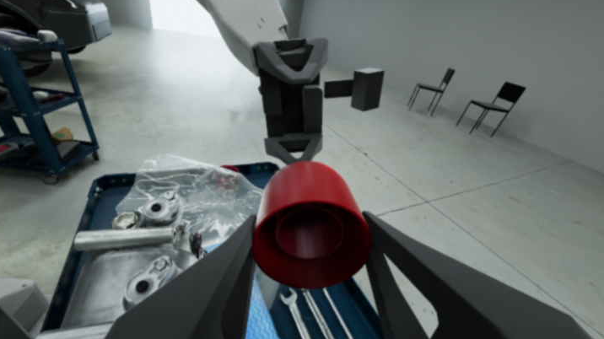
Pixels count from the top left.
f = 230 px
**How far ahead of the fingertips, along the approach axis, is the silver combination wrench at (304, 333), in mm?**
about 72 millimetres

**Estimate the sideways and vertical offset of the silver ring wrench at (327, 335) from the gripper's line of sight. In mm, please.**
44 millimetres right; 270 millimetres down

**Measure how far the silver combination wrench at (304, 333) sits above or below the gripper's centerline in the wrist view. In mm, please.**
265 millimetres down

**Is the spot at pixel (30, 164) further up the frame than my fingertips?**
yes

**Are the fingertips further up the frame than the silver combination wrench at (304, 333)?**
yes

